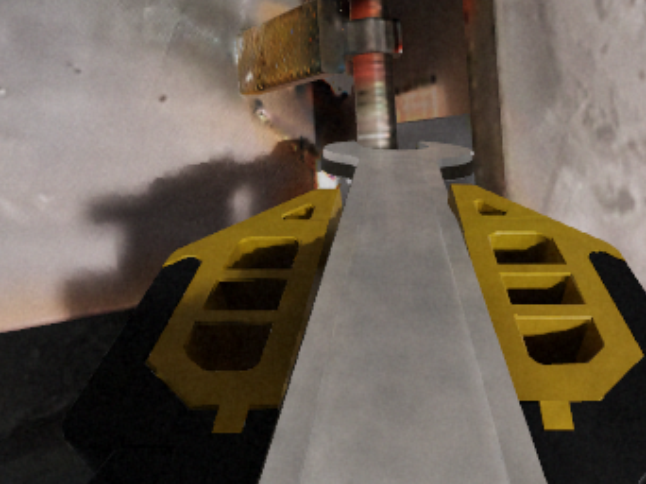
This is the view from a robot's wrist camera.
Seen from the camera, the yellow-brown bracket seen at (x=303, y=59) lies at a depth of 10.0 inches.
The distance from the camera to the point at (x=91, y=458) is 3.4 inches.
Comparing the point at (x=357, y=331) and the point at (x=399, y=155), the more distant object is the point at (x=399, y=155).
The real-world distance between the point at (x=399, y=155) and the point at (x=357, y=331) is approximately 5.7 inches.
The picture puts the point at (x=628, y=441) at a depth of 3.1 inches.
Of the two, the point at (x=495, y=354) and the point at (x=335, y=284), the one nearest the camera is the point at (x=495, y=354).
